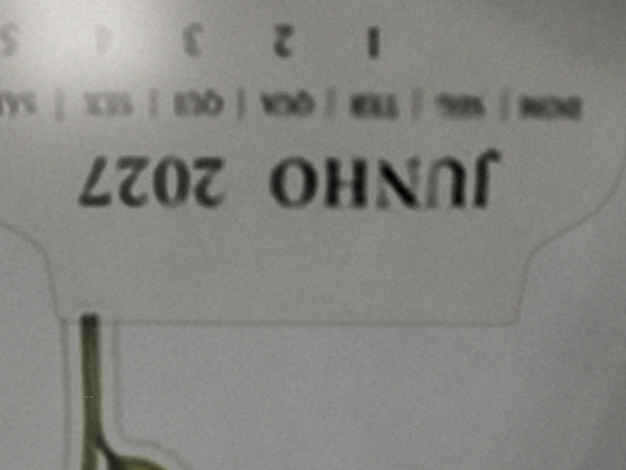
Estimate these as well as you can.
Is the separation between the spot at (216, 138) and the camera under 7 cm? no
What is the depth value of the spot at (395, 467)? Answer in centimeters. 12.6
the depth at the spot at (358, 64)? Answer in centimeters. 11.7
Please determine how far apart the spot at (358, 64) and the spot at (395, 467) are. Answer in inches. 1.8
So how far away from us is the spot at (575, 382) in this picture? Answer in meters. 0.126
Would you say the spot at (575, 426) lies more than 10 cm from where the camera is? yes
